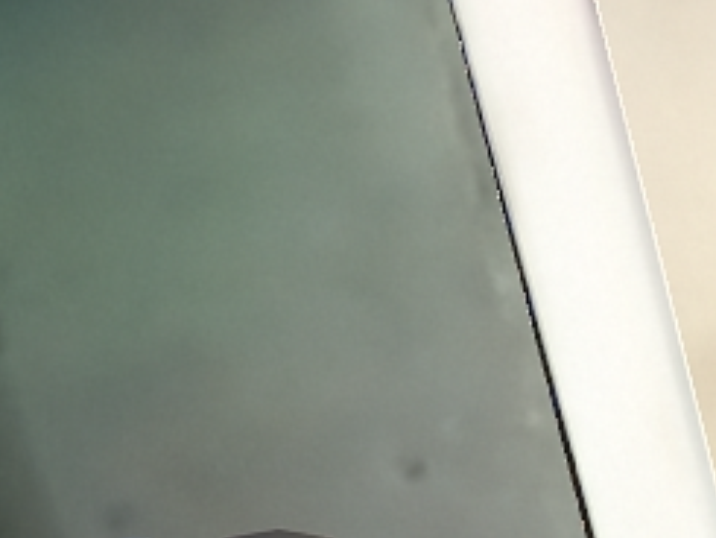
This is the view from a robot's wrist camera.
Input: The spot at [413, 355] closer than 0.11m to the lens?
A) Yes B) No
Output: B
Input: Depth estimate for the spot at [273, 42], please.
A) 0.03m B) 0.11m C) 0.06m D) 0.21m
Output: D
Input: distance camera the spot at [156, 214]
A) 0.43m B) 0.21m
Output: B
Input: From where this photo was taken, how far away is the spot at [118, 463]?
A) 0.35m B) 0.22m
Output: B
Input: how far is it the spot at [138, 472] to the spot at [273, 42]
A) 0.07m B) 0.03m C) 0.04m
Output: A
